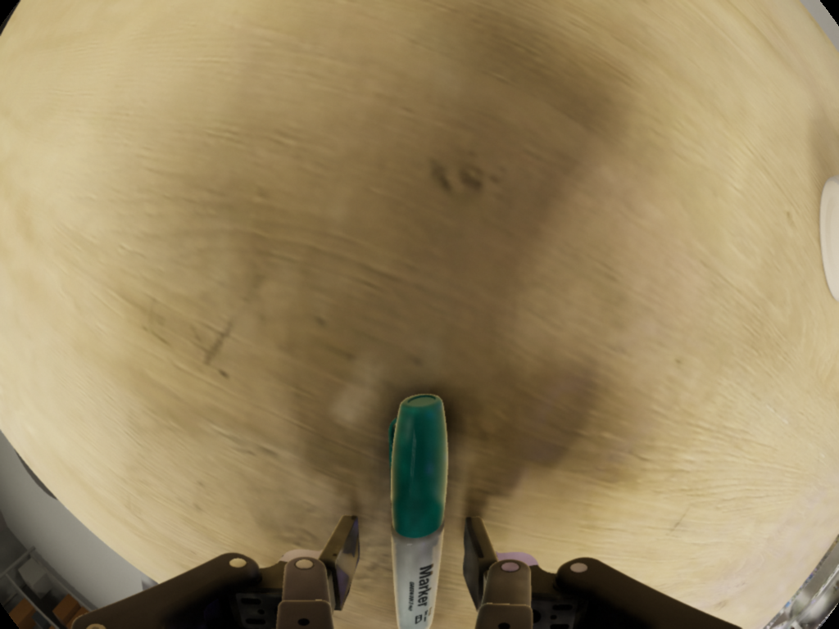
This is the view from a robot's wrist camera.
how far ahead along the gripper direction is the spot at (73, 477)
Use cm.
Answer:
1.3
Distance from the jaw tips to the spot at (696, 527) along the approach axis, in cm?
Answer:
1.6
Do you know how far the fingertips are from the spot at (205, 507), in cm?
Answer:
10.0
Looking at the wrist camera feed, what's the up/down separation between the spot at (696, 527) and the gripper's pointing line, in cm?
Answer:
down: 3.4
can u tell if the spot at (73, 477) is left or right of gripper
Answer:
left
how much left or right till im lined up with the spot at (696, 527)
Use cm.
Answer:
right: 16.5
